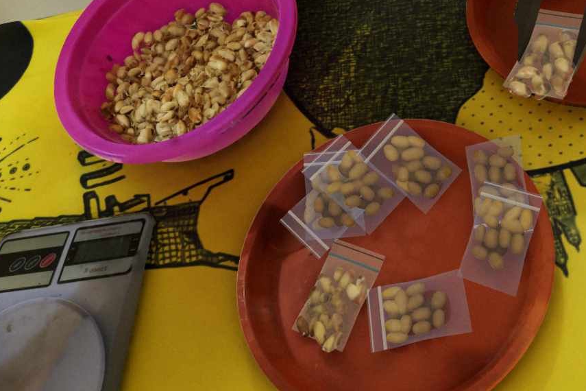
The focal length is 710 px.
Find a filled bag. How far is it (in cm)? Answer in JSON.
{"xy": [485, 252], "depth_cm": 54.4}
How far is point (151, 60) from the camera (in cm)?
76.8
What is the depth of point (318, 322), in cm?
55.3
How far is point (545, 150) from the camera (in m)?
0.604
